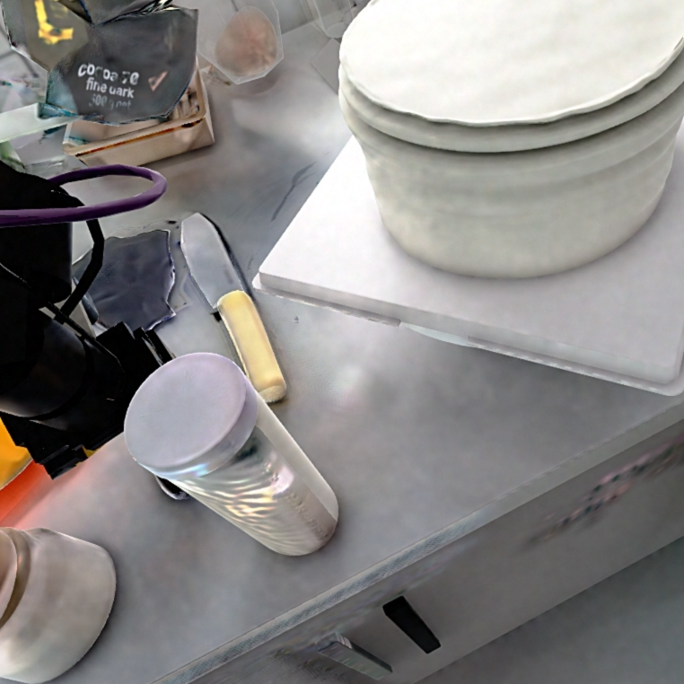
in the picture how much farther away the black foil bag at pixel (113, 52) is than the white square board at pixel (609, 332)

Around 13.1 in deeper.

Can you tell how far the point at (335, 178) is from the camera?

Approximately 18.2 in.

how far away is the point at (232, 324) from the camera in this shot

21.3 in or so.

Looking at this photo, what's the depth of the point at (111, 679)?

Estimated at 15.8 in.

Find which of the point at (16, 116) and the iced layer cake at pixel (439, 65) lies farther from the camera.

It would be the point at (16, 116).

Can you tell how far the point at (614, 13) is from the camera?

Close to 11.9 in.

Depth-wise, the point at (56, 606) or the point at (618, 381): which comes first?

Should be the point at (618, 381).

